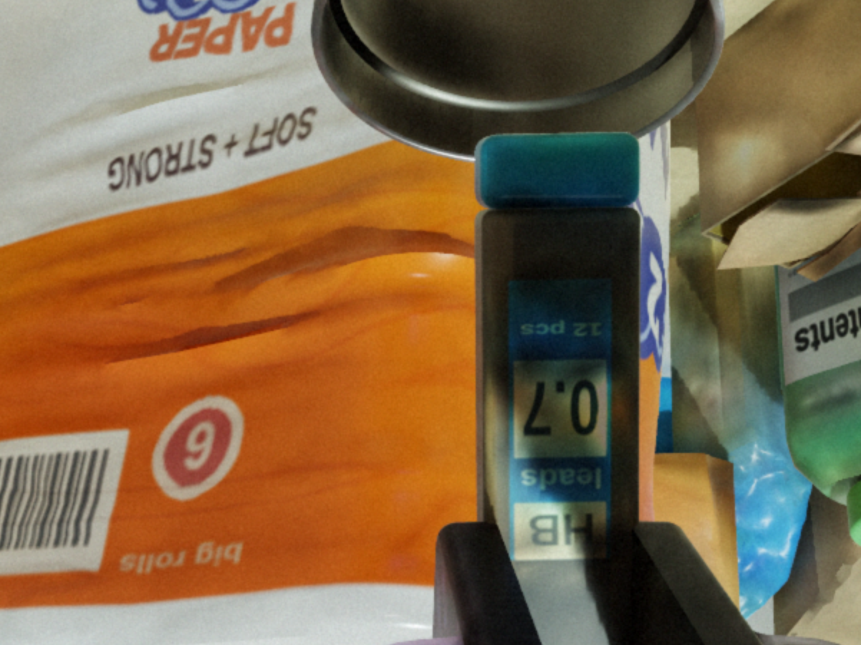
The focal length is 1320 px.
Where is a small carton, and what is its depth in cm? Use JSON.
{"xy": [814, 93], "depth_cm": 49.6}
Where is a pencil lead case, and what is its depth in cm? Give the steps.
Position in the image: (532, 449)
Opposite edges: (475, 430), (638, 430)
Apparent size = 638 - 475 = 163 px
Actual size: about 2.0 cm
Distance = focal length * actual size / apparent size = 1320 * 2.0 / 163 = 16.2 cm
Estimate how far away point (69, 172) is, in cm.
49.0
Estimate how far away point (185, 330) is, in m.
0.425
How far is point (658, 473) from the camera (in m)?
0.592
